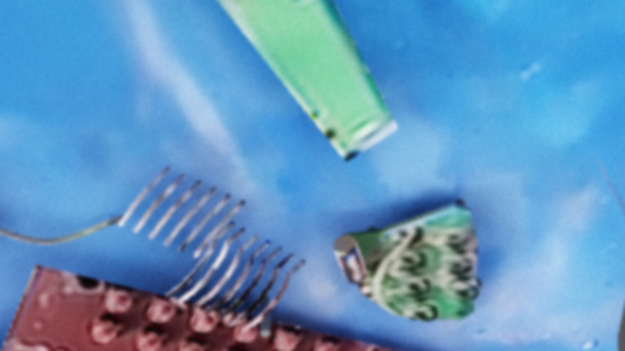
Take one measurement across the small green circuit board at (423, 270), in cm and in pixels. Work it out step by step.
Physical span ≈ 3.6 cm
Edges: (359, 289), (477, 254)
Apparent span = √((477 − 359)² + (289 − 254)²) = 123 px
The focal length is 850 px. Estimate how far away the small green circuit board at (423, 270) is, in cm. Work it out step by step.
Depth = focal length × physical span ÷ apparent span = 850 × 3.6 ÷ 123 = 24.9 cm
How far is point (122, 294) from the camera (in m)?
0.241
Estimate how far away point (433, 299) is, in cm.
26.1
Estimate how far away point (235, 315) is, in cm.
25.4
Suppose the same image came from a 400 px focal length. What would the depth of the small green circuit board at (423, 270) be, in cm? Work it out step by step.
Depth = focal length × physical span ÷ apparent span = 400 × 3.6 ÷ 123 = 11.7 cm
